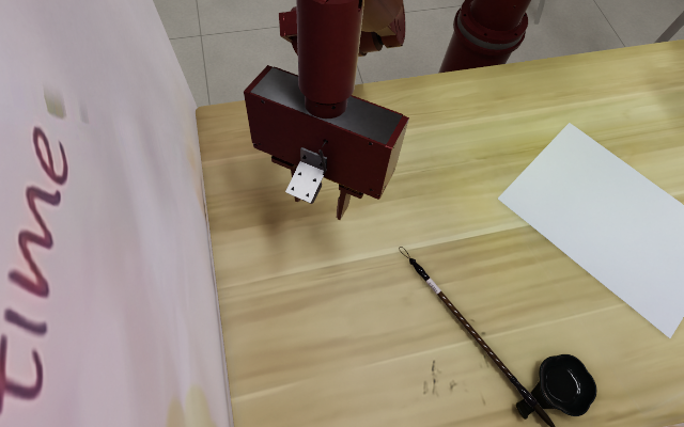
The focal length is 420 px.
What is the Euclidean distance between the sumi brush at pixel (499, 364) and the black ink pot at pixel (557, 384)?
1. 78 mm 2. 54 mm
=> 1
gripper aperture needed for the black ink pot?
1. 71 mm 2. 120 mm 3. 42 mm 4. 25 mm
=> 1
camera to the sumi brush distance pls
1. 520 mm 2. 1056 mm
=> 1
